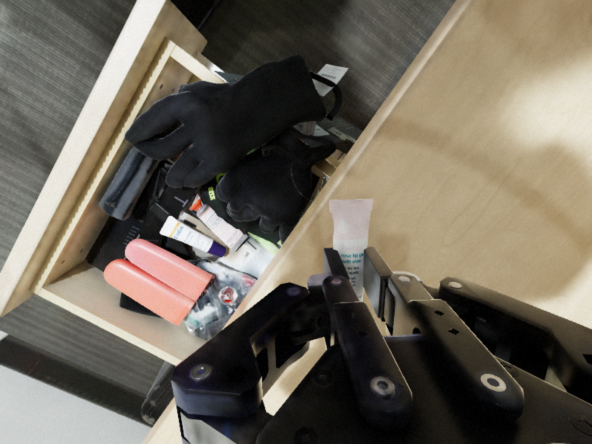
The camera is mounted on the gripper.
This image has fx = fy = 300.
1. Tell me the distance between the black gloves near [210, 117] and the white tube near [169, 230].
6.5 inches.
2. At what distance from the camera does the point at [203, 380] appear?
3.0 inches.
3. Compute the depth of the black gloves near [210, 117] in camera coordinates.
10.8 inches.
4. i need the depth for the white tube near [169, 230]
14.6 inches.
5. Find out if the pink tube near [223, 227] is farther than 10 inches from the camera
Yep.
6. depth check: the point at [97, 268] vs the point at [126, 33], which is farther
The point at [97, 268].
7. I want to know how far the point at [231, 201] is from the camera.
13.3 inches.
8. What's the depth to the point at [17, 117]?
34.4 inches.
